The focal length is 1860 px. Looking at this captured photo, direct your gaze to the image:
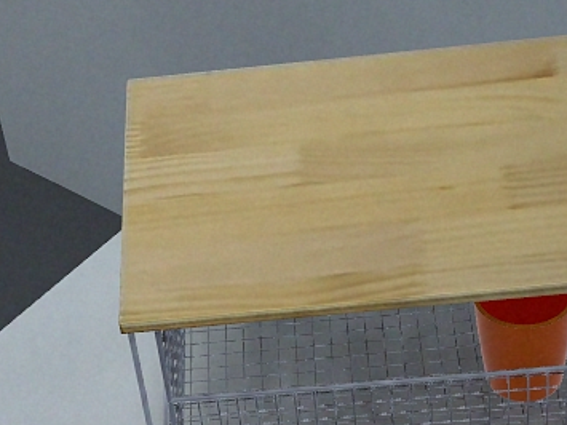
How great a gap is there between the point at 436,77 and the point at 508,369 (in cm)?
23.1

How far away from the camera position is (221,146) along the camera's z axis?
4.309 feet

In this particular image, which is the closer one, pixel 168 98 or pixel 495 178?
pixel 495 178

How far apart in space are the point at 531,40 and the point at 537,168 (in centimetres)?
14.6

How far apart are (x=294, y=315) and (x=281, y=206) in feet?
0.327

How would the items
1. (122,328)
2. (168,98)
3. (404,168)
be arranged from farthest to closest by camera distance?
(168,98) → (404,168) → (122,328)

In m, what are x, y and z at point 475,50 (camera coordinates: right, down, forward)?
(0.140, -0.119, 1.371)

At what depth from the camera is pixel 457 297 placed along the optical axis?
118.3 centimetres

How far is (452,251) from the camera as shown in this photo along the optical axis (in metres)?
1.209

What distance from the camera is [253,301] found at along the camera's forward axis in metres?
1.191

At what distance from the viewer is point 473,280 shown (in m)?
1.187

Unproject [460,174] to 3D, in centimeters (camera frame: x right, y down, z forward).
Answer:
(12.0, -2.5, 126.6)

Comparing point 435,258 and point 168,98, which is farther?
point 168,98

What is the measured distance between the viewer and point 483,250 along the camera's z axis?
120.8cm

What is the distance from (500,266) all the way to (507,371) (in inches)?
3.48

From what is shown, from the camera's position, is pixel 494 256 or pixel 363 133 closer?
pixel 494 256

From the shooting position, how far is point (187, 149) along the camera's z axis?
131.4 cm

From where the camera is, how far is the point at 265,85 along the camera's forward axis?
1.362 m

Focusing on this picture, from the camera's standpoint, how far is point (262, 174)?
4.216 feet

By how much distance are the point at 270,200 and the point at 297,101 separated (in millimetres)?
109

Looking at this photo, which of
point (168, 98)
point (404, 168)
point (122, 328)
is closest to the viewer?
point (122, 328)

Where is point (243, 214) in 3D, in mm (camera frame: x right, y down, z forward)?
(-27, 2, 1255)

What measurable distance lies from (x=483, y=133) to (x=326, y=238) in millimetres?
148
